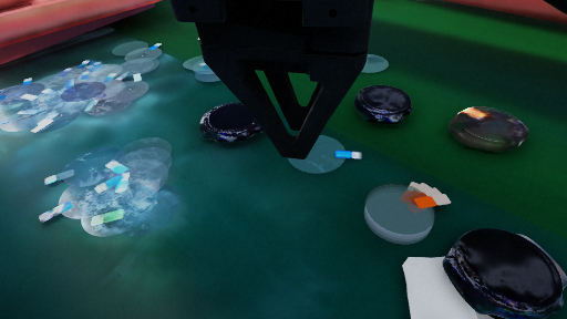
Query: Compare the depth of the peeled film near (x=33, y=101) and pixel (x=398, y=280). Which is farther?
Result: I think the peeled film near (x=33, y=101).
Query: Distance of pixel (x=521, y=236) from the lens?
Result: Depth: 17.2cm.
Query: Straight-line distance, the peeled film near (x=33, y=101) to pixel (x=326, y=299)?
Result: Estimated: 33.3cm.
Query: What depth would a depth sensor at the camera report for pixel (x=8, y=52)?
Result: It's 40.1cm away.
Query: Does pixel (x=76, y=133) appear closer to the camera than pixel (x=326, y=299) in this picture?
Result: No.
Query: From the camera, how far is pixel (x=478, y=68)?
Result: Depth: 33.5cm.
Query: What's the depth of pixel (x=79, y=42) in this frame?
Result: The depth is 44.0cm.
